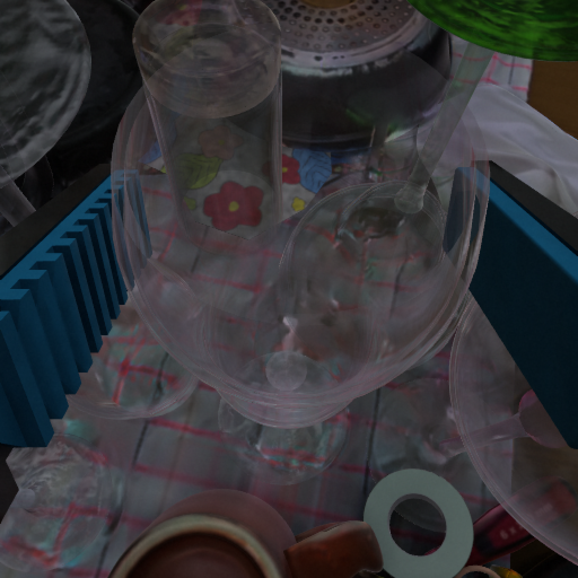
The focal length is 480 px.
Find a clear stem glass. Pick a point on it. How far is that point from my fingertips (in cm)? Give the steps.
Where the fingertips would meet: pixel (295, 209), depth: about 8.7 cm
Clear stem glass: pixel (331, 282), depth: about 14.2 cm
Forward = object depth - fingertip depth = 14.2 - 8.7 = 5.5 cm
Right of the fingertips: about 1.1 cm
Down from the fingertips: about 1.3 cm
Straight-line distance = sqrt(forward^2 + right^2 + down^2) = sqrt(5.5^2 + 1.1^2 + 1.3^2) = 5.8 cm
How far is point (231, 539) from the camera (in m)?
0.155
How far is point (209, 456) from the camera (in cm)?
25.5
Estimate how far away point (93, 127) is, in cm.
30.0
